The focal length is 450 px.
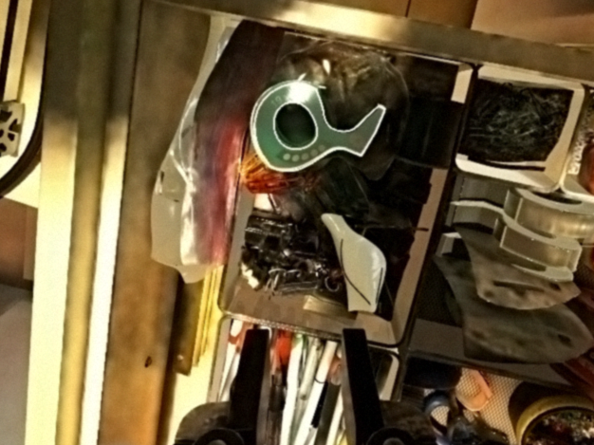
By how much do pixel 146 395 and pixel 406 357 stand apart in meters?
0.227

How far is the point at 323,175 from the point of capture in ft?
1.074

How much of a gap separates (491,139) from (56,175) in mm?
283

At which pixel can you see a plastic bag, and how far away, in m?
(225, 113), 0.302 m

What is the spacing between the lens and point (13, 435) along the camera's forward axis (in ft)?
3.202

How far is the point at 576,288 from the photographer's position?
0.325 m

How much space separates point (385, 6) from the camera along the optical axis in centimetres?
95.5

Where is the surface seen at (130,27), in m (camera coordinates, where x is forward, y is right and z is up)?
(0.221, -0.088, 0.104)

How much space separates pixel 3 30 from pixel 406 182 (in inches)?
12.03

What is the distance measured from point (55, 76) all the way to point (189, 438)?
178mm

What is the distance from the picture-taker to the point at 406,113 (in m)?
0.316

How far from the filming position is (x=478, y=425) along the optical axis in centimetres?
44.5

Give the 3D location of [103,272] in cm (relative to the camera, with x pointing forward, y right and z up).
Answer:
(27.9, -11.5, -2.5)

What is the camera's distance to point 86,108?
0.722 ft

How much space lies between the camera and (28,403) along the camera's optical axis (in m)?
0.285

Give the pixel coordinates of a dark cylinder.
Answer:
[426, 134]

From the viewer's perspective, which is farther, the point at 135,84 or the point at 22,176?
the point at 22,176
